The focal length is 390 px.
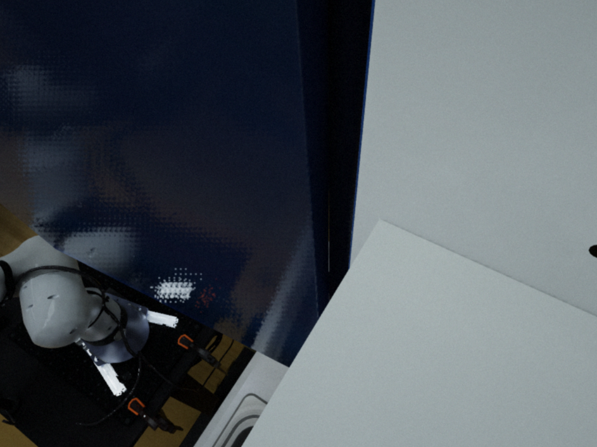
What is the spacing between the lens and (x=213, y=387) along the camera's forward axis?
1.850 metres

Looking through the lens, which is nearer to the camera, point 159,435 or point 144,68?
point 144,68

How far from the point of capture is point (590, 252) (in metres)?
0.090

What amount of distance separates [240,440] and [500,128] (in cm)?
109.0

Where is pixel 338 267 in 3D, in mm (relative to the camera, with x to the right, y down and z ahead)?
(25, 27, 241)

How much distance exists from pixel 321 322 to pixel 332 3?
0.089 meters

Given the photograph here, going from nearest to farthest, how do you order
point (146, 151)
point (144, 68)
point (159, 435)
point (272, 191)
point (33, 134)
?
point (144, 68)
point (272, 191)
point (146, 151)
point (33, 134)
point (159, 435)

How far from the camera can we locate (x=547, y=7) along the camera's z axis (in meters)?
0.060

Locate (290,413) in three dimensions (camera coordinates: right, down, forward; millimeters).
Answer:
(-2, 47, 97)

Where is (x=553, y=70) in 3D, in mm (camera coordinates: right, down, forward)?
(44, -26, 66)

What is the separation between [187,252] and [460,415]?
236 mm

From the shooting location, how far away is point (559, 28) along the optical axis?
61 mm

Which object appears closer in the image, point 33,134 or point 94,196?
point 33,134

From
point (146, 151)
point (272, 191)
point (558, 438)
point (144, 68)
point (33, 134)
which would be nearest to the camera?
point (558, 438)

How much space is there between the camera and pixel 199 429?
5.545ft

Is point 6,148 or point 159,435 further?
point 159,435

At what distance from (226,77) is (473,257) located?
0.307 feet

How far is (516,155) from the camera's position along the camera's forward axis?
8.2cm

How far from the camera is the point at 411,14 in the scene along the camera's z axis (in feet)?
0.236

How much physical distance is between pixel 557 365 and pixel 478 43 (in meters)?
0.082

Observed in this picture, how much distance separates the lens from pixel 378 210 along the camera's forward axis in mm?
125

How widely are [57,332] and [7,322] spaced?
57.5cm

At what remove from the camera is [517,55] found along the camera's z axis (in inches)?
2.64
